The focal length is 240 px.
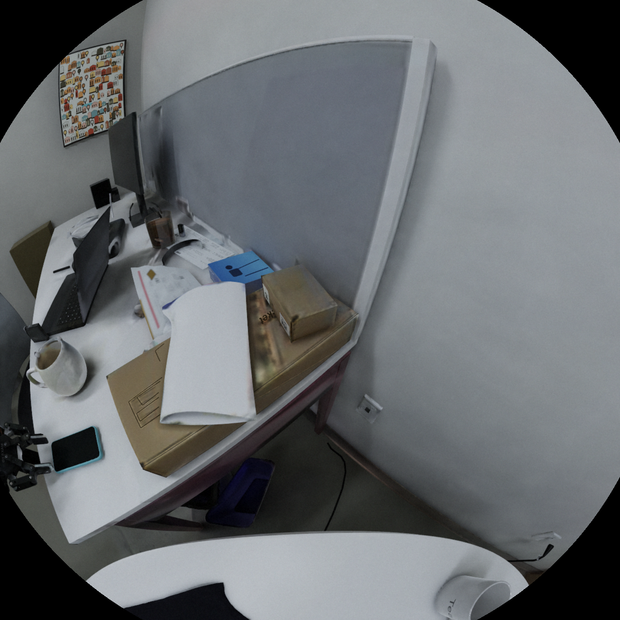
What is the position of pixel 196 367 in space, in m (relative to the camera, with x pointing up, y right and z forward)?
(-0.084, -0.166, 0.323)

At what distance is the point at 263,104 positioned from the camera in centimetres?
35.7

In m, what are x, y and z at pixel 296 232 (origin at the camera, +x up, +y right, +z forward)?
(0.160, -0.029, 0.486)

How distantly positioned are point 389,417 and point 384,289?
1.340 ft

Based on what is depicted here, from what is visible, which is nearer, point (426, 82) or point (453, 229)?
point (426, 82)

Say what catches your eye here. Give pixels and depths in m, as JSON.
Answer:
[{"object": "cream mug", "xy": [65, 371], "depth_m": 0.288}, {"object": "long brown cardboard box", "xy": [154, 450], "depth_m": 0.242}, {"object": "teal phone", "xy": [79, 454], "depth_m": 0.241}, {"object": "blue bin", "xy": [238, 498], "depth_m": 0.739}, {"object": "small brown cardboard box", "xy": [298, 313], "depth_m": 0.377}, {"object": "laptop", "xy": [91, 274], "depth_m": 0.473}]

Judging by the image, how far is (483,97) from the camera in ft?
0.535

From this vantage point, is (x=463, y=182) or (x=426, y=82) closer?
(x=426, y=82)

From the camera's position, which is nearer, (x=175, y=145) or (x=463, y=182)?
(x=463, y=182)

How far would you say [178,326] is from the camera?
0.394 metres

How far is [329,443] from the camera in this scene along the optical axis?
1.010 metres

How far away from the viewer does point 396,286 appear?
0.426 m

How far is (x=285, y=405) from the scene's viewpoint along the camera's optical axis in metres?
0.438

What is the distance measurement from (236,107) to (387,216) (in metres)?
0.447

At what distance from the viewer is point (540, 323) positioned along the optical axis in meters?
0.246

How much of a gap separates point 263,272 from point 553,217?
584 millimetres

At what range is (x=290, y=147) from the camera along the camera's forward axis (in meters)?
0.377

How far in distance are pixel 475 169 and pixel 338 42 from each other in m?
0.276
